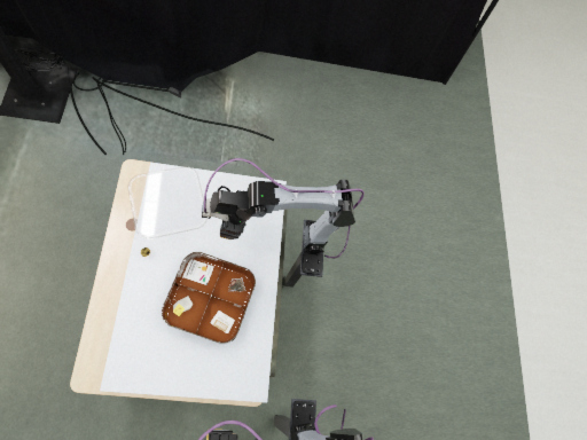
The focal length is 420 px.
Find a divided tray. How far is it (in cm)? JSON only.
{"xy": [214, 289], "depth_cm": 144.5}
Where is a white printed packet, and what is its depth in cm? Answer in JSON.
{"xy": [197, 273], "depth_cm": 145.0}
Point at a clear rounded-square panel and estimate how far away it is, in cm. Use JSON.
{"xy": [162, 198], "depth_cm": 152.8}
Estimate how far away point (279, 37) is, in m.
2.483
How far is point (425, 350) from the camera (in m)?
2.091
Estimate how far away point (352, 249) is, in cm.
222.1
